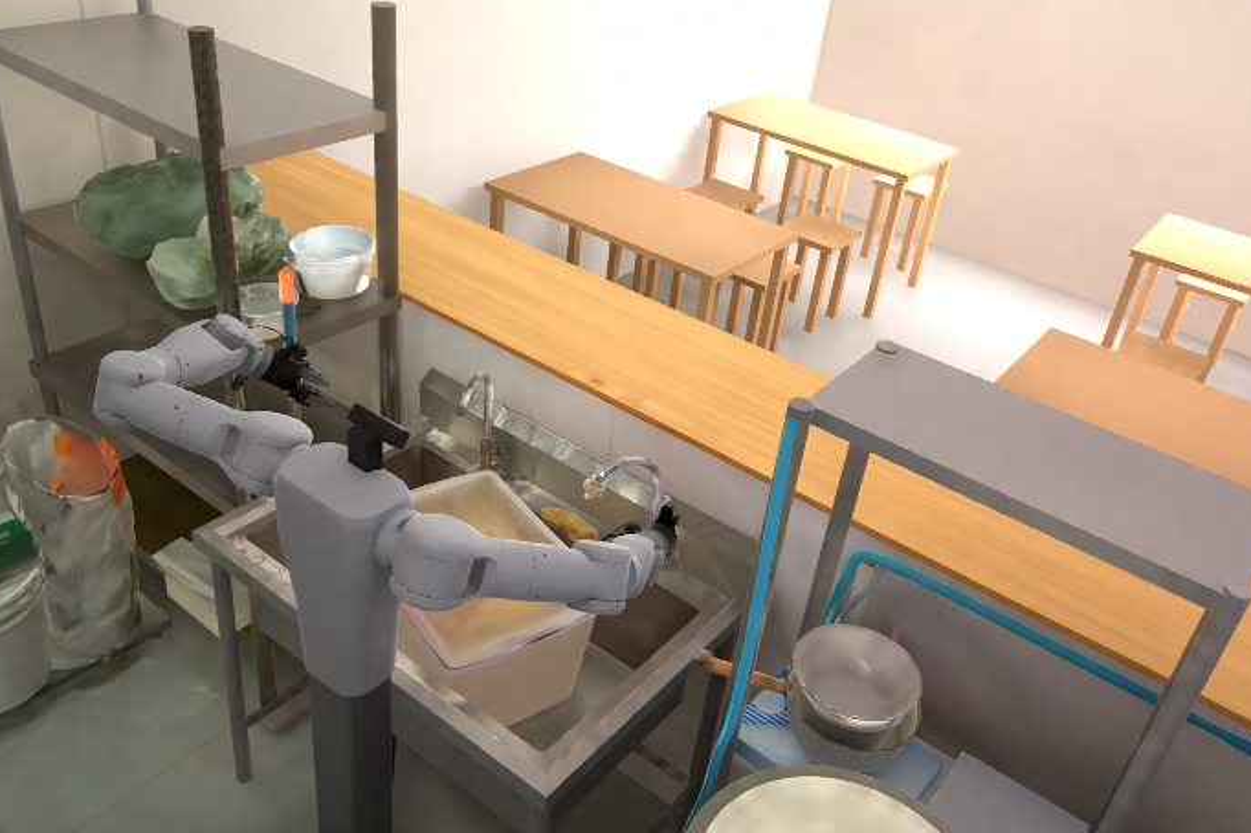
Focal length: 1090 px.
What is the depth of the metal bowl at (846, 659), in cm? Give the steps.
Actual span ≈ 22.6 cm
Opposite edges: (795, 646), (915, 705)
Apparent span = sqrt((915 - 795)^2 + (705 - 646)^2) = 134 px
Distance from the camera = focal length * actual span / apparent span = 1090 * 22.6 / 134 = 183.8 cm
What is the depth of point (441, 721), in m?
1.955
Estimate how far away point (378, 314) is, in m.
2.657
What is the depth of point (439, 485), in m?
2.448
